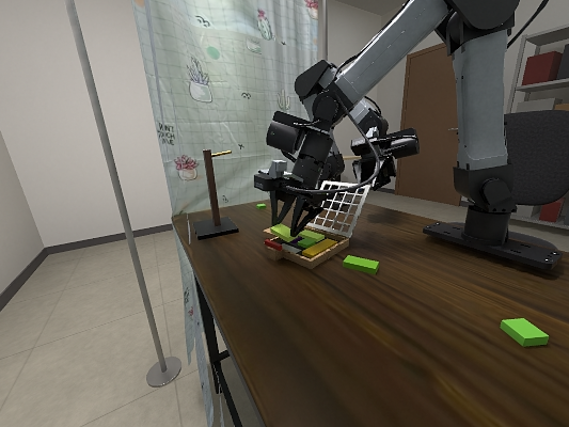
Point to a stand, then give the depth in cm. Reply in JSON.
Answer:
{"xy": [219, 226], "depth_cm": 62.2}

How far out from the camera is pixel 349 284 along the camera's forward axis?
36.9 cm

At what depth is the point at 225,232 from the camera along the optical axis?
0.593m

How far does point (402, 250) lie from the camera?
46.9 cm

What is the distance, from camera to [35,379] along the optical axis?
1.070 metres

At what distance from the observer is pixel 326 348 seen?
0.258 meters

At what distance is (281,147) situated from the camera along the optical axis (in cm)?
47.7

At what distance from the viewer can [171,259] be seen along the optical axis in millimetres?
2112

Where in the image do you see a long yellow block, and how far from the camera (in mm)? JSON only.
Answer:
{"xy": [321, 244], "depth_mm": 477}

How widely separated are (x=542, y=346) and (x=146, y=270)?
2.228 metres

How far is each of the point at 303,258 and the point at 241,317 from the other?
0.503 ft

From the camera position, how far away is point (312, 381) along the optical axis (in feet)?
0.733

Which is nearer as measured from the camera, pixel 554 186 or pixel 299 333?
pixel 299 333

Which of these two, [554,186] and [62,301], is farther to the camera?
[62,301]

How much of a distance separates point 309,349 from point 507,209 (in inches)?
15.64

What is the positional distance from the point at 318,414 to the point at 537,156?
1.496m

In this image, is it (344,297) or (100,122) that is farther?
(100,122)

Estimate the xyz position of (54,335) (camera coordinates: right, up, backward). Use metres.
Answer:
(-1.247, -0.667, -1.316)

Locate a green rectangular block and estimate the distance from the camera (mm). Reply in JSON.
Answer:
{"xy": [370, 264], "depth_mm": 403}

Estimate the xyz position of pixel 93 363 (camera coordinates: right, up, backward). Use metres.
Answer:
(-0.896, -0.706, -1.131)
